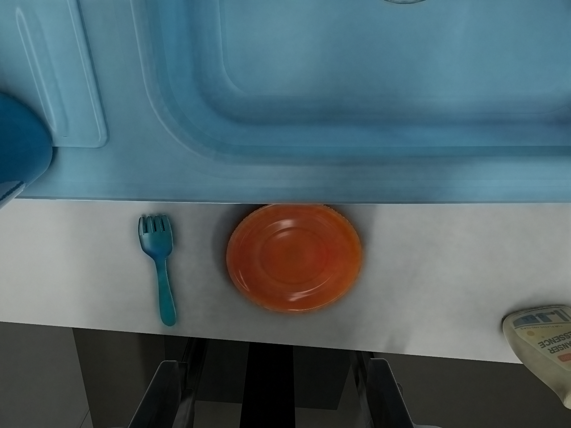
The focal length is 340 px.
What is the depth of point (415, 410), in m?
1.41
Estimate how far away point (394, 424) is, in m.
0.10
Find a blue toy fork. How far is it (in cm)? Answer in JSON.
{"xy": [160, 244], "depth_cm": 25.0}
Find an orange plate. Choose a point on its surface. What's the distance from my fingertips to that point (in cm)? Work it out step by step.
Where the fingertips would meet: pixel (275, 361), depth ≈ 14.6 cm
Orange plate: pixel (299, 265), depth ≈ 26.3 cm
Ahead = object depth − fingertip depth = 26.3 − 14.6 = 11.7 cm
Right of the fingertips ≈ 1.5 cm
Down from the fingertips ≈ -2.3 cm
Total distance = √(ahead² + right² + down²) = √(11.7² + 1.5² + (-2.3)²) = 12.0 cm
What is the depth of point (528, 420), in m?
1.44
